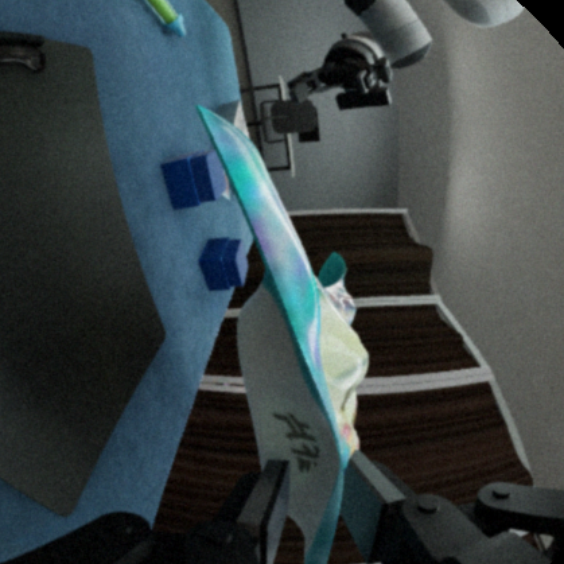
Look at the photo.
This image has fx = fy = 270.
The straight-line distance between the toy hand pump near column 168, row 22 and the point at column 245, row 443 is 832 mm.
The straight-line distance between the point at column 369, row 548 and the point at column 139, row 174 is 317 mm.
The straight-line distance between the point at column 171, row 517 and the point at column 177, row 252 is 609 mm.
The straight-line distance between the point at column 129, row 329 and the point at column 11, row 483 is 169 mm.
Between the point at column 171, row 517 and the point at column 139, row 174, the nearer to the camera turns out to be the point at column 139, row 174.
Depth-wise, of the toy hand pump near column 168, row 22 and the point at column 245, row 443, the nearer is the toy hand pump near column 168, row 22.
